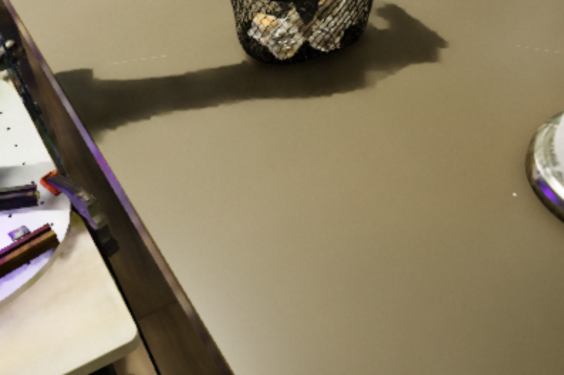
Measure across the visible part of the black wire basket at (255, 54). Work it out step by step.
True span ≈ 15.9 cm
Opposite edges: (231, 4), (372, 4)
Span in the image = 372 − 231 = 141 px
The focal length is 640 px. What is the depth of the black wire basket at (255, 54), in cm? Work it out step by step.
Depth = focal length × true span ÷ span in the image = 640 × 15.9 ÷ 141 = 72.2 cm
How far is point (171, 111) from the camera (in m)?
0.698
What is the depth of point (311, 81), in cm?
71.6
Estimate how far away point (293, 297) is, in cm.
52.1
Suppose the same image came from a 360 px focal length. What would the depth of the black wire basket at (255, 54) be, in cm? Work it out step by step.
Depth = focal length × true span ÷ span in the image = 360 × 15.9 ÷ 141 = 40.6 cm
